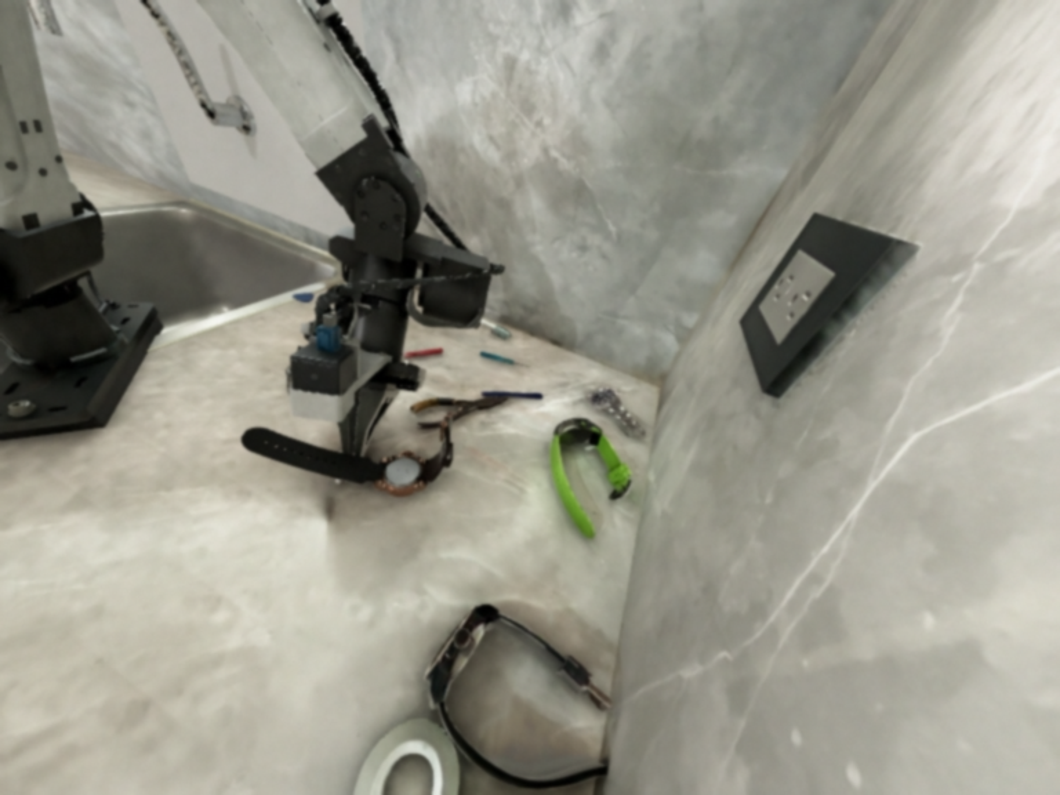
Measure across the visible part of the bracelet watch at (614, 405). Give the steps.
Real span ≈ 8.7 cm
Endpoints: (596, 390), (645, 432)
Span in pixels = √((645 - 596)² + (432 - 390)²) = 65 px
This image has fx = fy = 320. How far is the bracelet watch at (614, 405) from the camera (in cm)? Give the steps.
Depth = focal length · real span / span in pixels = 320 · 8.7 / 65 = 42.8 cm
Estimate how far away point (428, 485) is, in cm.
31.8
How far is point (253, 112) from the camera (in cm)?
53.8
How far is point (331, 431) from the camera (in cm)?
34.2
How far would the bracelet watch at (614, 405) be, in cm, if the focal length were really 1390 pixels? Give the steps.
Depth = focal length · real span / span in pixels = 1390 · 8.7 / 65 = 186.0 cm
